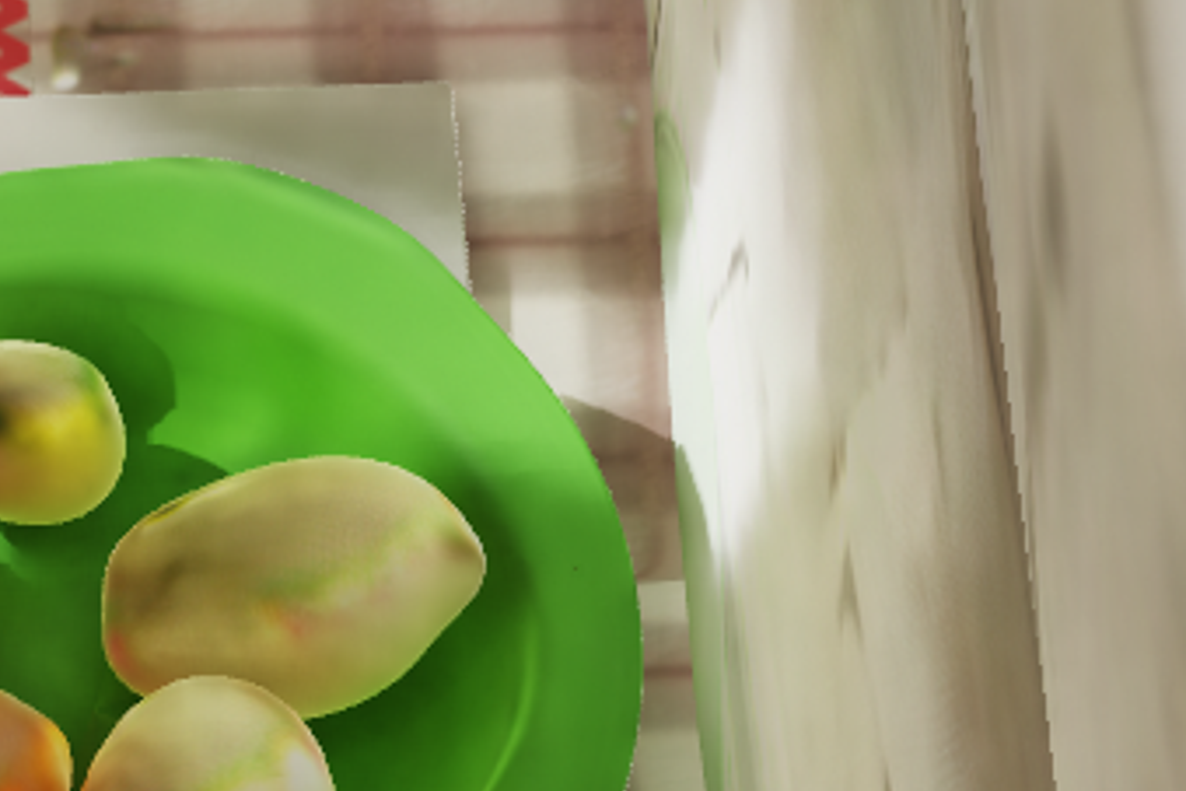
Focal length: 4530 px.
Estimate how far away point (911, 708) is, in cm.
76.0
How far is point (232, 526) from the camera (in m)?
0.845
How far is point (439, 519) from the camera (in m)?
0.852
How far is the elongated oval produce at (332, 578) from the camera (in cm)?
85.9
